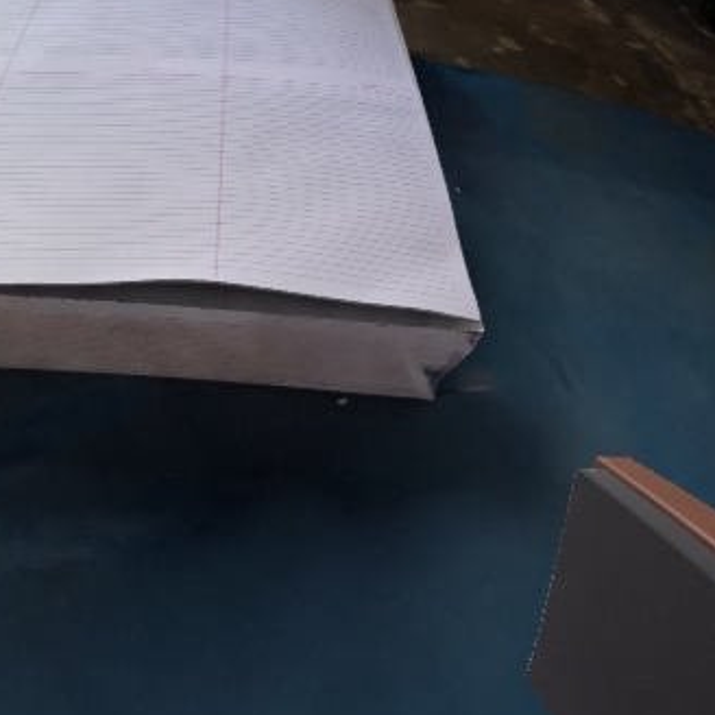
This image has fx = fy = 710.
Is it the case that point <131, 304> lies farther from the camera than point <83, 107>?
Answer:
No
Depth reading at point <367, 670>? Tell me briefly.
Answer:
43.7 cm or so.
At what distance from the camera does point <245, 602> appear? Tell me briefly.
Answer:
Roughly 44.4 cm.
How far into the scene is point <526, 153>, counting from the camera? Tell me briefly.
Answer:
81.6 cm, roughly.
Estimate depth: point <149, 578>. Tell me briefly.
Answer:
43.8 cm or so.
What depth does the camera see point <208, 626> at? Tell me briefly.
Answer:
Maybe 42.9 cm.
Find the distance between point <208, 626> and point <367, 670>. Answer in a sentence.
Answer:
It's about 11.0 cm.
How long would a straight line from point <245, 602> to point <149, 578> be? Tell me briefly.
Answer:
Approximately 6.6 cm.
